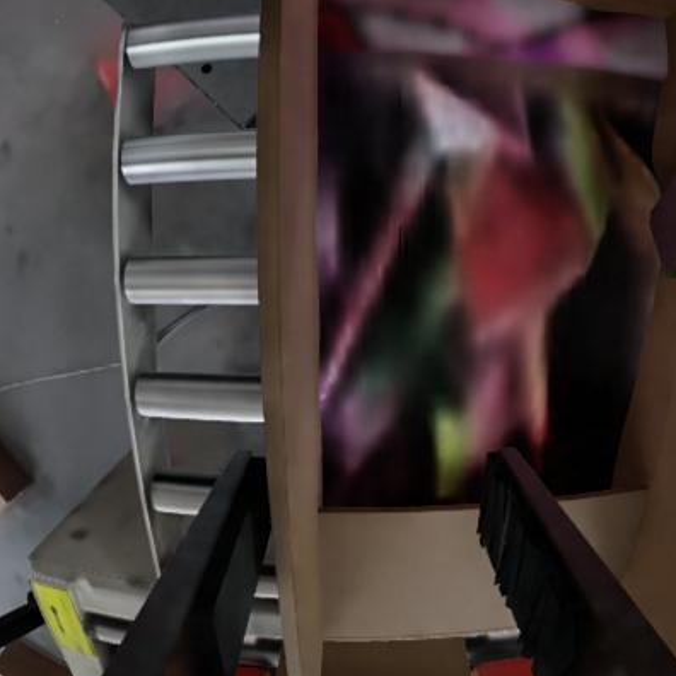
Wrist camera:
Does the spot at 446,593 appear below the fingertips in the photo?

Yes.

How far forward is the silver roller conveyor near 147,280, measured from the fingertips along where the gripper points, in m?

Roughly 0.154 m.

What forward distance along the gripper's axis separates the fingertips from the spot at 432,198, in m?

Roughly 0.040 m.

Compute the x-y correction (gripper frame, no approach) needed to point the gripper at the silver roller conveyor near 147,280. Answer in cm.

Left 11.3 cm, then up 2.6 cm.

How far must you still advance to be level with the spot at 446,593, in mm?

Roughly 22 mm.

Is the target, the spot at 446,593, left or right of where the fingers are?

Right.

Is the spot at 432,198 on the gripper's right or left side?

Right.

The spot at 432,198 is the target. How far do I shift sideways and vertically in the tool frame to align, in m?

Right 0.016 m, then up 0.063 m.

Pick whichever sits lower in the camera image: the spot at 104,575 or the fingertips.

The spot at 104,575.

